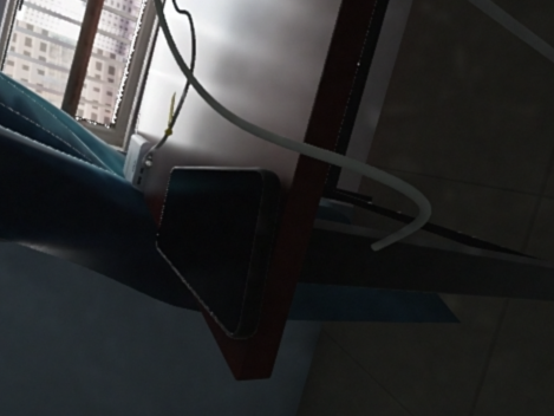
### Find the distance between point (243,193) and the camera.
14.3 centimeters.

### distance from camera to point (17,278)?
56.2 centimeters.

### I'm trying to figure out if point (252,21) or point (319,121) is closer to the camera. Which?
Point (319,121).

